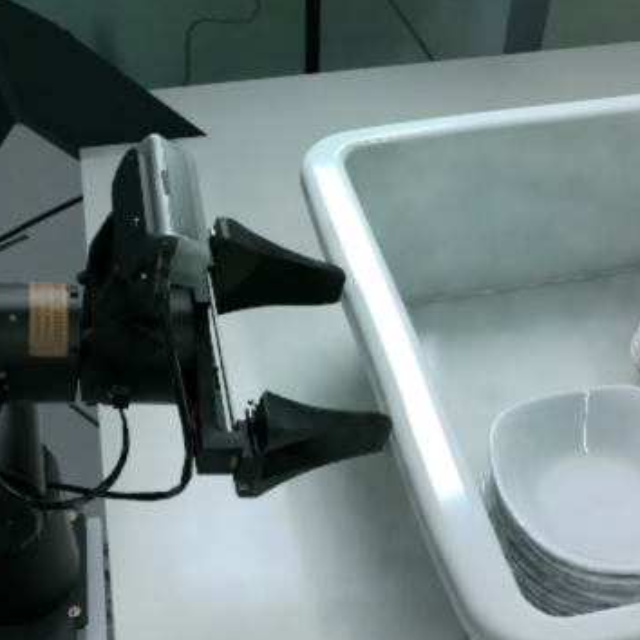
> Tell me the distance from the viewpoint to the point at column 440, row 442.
52 cm.
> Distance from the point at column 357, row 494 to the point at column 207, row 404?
23 cm.
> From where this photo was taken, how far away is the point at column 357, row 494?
68 cm.
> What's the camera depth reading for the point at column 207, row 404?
47 cm.
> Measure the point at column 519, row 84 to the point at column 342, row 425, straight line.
65 cm.
